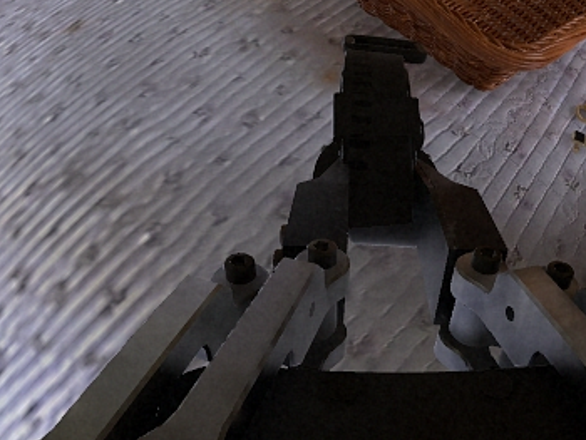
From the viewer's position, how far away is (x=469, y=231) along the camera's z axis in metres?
0.08

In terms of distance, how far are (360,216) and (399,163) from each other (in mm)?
19

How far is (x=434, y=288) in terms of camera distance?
0.09 metres

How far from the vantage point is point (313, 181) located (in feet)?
0.34

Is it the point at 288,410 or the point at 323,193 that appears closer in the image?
the point at 288,410

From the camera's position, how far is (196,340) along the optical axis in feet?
0.17

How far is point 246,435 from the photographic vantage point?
0.04m

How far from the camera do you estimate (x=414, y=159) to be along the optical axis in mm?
120

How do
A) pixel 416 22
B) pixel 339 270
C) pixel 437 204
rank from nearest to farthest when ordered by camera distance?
pixel 339 270
pixel 437 204
pixel 416 22

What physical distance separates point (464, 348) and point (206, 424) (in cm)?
5.4

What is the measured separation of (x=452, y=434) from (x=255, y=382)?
0.073 ft

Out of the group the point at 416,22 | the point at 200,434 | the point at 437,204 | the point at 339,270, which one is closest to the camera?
the point at 200,434

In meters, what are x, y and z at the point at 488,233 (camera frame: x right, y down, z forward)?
(0.039, 0.003, 0.080)

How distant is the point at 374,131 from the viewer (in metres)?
0.12

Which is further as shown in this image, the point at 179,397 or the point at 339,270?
the point at 339,270

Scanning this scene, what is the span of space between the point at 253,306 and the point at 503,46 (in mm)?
231

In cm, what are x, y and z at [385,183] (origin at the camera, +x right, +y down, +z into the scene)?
(2.6, -1.0, 11.8)

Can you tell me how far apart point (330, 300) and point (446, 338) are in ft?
0.09

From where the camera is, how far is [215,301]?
0.186ft

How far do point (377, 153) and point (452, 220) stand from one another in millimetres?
38

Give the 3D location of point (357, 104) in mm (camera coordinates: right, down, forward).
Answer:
(18, -32, 116)

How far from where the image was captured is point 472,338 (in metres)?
0.07

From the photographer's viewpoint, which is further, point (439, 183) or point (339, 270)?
point (439, 183)
